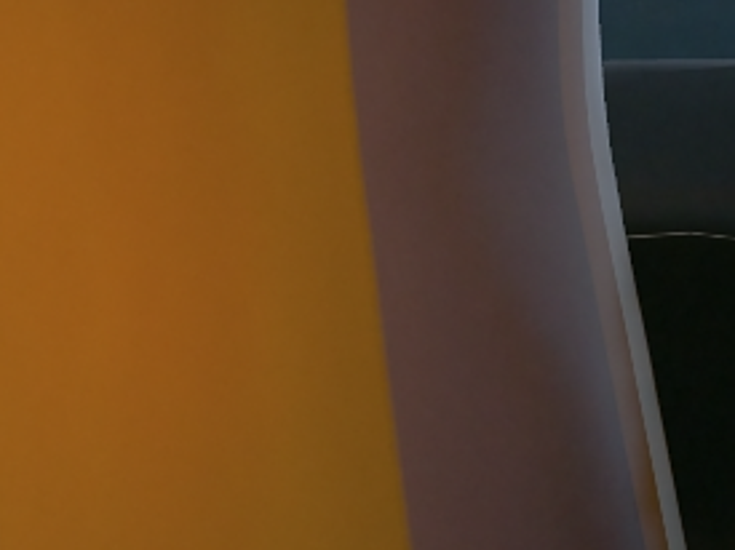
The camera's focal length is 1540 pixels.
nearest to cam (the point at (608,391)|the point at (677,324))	the point at (608,391)
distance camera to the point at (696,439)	7.6 inches
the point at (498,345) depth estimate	2.4 inches
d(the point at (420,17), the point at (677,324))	5.2 inches
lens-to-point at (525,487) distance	2.4 inches
